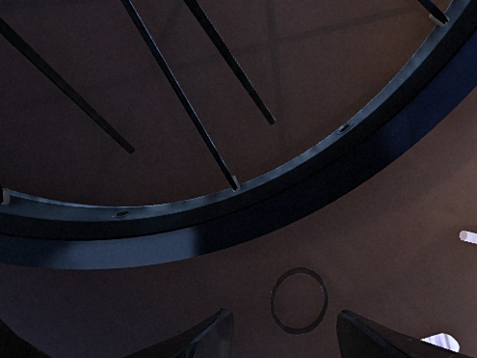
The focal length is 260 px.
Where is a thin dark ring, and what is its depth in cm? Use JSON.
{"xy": [284, 276], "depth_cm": 11.5}
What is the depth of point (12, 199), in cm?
9.7
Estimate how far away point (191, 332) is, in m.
0.08
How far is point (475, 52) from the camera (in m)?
0.07
